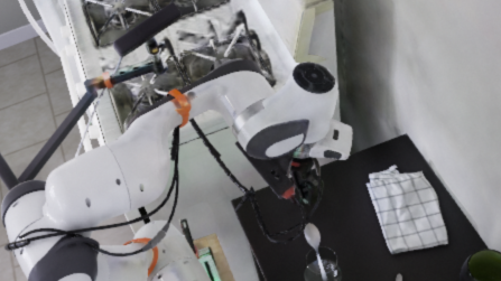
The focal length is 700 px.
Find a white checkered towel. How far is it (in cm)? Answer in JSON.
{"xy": [404, 213], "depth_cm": 171.9}
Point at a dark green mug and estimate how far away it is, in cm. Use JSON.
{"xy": [482, 274], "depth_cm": 157.6}
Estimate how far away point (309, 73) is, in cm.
110.6
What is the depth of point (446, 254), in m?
1.635
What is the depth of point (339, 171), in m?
1.844
